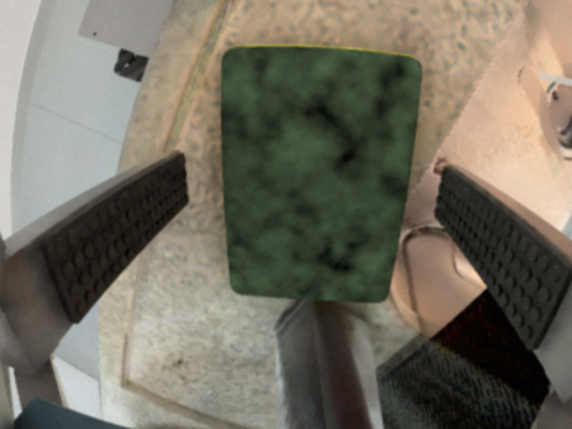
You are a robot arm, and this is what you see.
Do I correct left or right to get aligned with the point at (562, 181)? Right.
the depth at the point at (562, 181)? About 290mm.
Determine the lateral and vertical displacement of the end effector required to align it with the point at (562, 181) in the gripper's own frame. Right 278mm; down 36mm.
